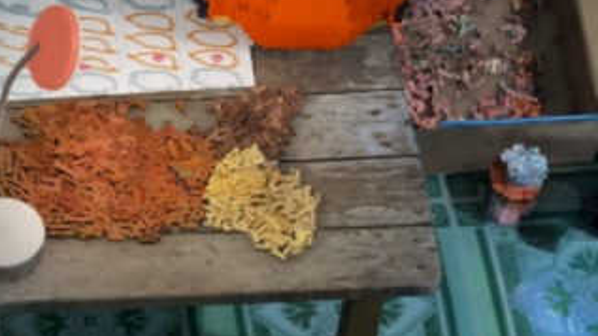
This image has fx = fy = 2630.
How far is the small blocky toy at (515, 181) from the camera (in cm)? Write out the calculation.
True size: about 10.6 cm
Opposite edges: (510, 224), (520, 145)
Size in the image = sqrt((520 - 510)^2 + (224 - 145)^2) = 80 px
Depth = focal length * true size / size in the image = 2630 * 10.6 / 80 = 348.5 cm
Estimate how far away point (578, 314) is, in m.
3.318
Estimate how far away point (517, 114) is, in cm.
350.3
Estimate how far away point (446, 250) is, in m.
3.378
